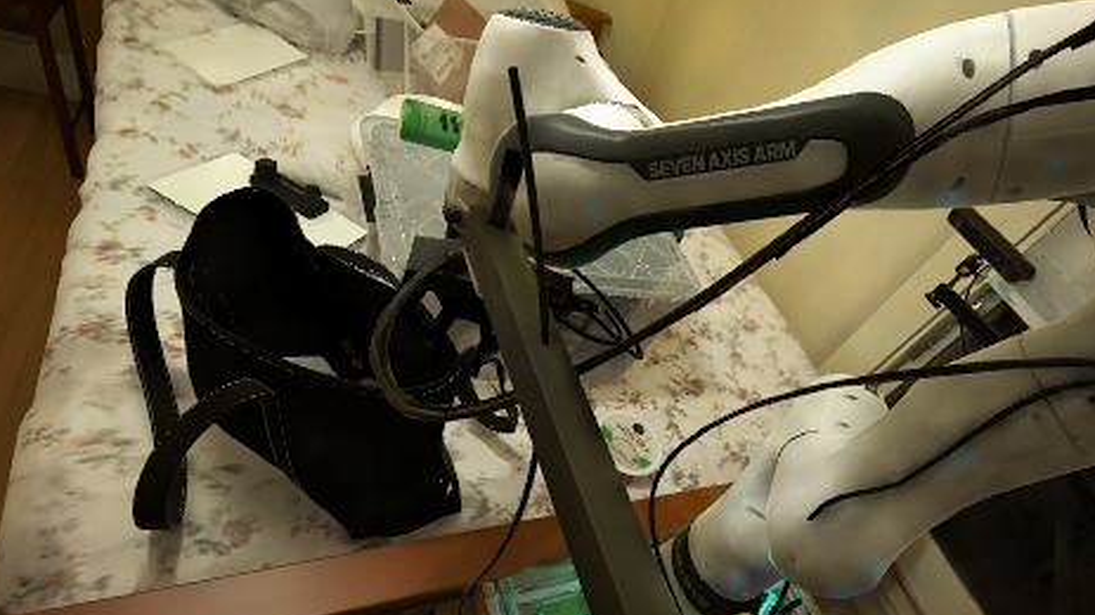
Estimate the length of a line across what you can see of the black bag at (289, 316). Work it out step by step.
True span ≈ 35.0 cm
Edge pixels: (285, 201), (296, 486)
Span in pixels = √((296 − 285)² + (486 − 201)²) = 285 px
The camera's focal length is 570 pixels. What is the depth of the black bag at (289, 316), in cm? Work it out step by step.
Depth = focal length × true span ÷ span in pixels = 570 × 35.0 ÷ 285 = 70.0 cm
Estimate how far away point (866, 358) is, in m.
1.49
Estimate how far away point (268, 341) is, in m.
0.83
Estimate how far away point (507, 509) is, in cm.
87.4
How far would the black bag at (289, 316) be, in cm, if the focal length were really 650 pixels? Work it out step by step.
Depth = focal length × true span ÷ span in pixels = 650 × 35.0 ÷ 285 = 79.8 cm
